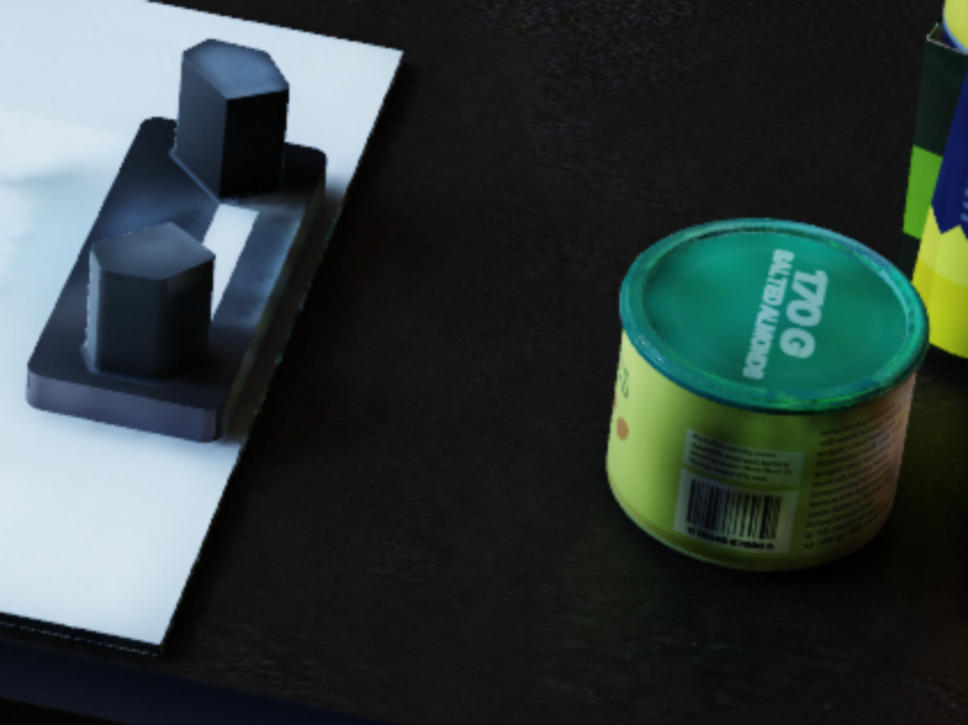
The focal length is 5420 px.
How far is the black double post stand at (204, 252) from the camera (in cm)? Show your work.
Physical size ≈ 6.2 cm
Endpoints: (99, 208), (284, 286)
Size in pixels = √((284 - 99)² + (286 - 208)²) = 201 px
Distance from the camera = focal length × physical size / size in pixels = 5420 × 6.2 / 201 = 167.2 cm
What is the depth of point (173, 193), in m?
1.619
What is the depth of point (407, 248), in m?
1.640
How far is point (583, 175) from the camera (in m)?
1.678
